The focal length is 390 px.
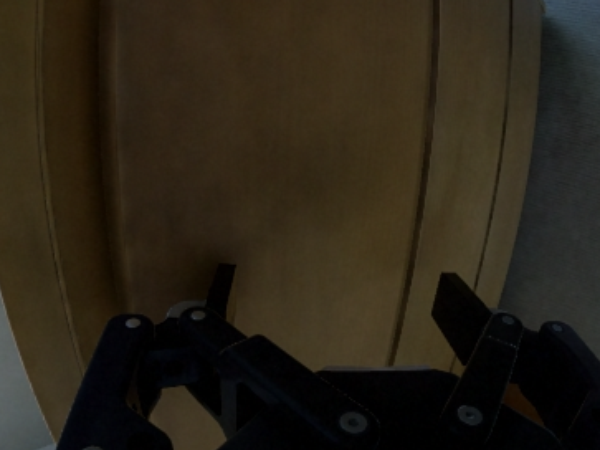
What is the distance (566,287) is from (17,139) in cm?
83.1

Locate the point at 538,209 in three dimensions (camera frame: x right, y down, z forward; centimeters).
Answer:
(46.1, -3.5, 67.0)

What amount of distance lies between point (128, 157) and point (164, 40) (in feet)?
0.13

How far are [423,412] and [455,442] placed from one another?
0.043 feet

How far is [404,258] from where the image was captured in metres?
0.28

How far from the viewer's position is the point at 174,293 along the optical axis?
0.460ft

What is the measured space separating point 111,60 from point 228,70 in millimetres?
43

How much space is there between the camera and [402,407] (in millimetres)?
82

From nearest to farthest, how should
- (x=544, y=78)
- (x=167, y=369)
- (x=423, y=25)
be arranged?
(x=167, y=369), (x=423, y=25), (x=544, y=78)

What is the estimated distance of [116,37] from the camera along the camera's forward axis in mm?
100

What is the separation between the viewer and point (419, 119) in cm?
24.7

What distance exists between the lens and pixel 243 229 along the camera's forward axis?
0.519 feet

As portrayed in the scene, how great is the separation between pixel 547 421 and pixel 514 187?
1.680ft

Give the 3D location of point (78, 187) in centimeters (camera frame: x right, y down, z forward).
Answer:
(-7.7, -1.4, 12.2)

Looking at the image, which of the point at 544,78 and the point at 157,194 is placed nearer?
the point at 157,194

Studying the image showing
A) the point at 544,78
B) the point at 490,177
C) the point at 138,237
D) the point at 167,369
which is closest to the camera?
the point at 167,369

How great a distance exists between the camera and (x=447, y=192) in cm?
31.9

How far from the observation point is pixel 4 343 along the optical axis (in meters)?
0.54

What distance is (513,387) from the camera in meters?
0.74

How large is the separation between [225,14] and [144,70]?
0.124 feet

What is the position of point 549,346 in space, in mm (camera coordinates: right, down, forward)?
(83, 38, 108)

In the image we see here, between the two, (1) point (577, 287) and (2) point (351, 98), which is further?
(1) point (577, 287)

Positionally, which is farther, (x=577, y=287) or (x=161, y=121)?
(x=577, y=287)
